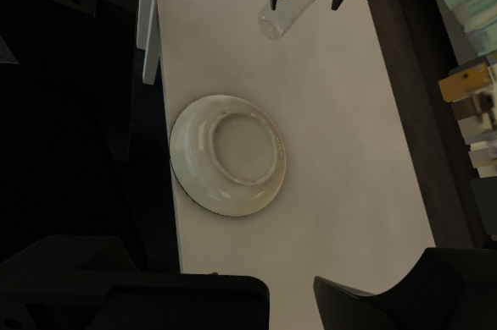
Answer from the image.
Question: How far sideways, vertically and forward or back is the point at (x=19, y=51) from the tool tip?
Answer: Left 34.7cm, up 18.9cm and forward 19.4cm.

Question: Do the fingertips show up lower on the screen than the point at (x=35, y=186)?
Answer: Yes.

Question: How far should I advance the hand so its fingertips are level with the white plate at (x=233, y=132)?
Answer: About 15.0cm.

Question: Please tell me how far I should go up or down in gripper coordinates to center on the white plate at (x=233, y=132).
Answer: Up 8.4cm.

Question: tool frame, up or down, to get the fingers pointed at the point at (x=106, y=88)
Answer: Up.

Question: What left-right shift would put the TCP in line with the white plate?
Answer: Left 4.6cm.

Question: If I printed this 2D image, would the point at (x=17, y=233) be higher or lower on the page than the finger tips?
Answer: Higher.

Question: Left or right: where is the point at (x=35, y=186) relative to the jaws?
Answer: Left.

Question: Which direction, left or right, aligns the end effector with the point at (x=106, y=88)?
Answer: Left.

